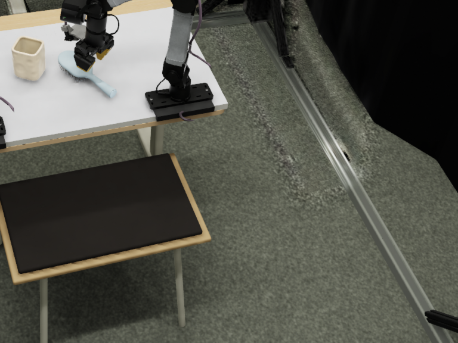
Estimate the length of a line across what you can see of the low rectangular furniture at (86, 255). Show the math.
True size ≈ 58.6 cm
Opposite edges: (10, 270), (209, 233)
Size in pixels = √((209 − 10)² + (270 − 233)²) = 202 px
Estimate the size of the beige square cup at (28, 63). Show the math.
True size ≈ 13.1 cm
Opposite edges: (27, 36), (30, 80)
Size in pixels = √((30 − 27)² + (80 − 36)²) = 44 px
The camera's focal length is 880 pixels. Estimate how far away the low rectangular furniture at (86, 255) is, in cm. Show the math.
Distance from the camera = focal length × true size ÷ size in pixels = 880 × 58.6 ÷ 202 = 255.3 cm
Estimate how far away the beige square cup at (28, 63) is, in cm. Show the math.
Distance from the camera = focal length × true size ÷ size in pixels = 880 × 13.1 ÷ 44 = 262.0 cm
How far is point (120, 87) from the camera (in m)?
2.682
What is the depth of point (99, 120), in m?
2.574
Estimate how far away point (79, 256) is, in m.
2.516
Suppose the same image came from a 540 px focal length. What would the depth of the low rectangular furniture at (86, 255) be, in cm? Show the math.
Distance from the camera = focal length × true size ÷ size in pixels = 540 × 58.6 ÷ 202 = 156.7 cm
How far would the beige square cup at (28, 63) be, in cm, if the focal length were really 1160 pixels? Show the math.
Distance from the camera = focal length × true size ÷ size in pixels = 1160 × 13.1 ÷ 44 = 345.4 cm
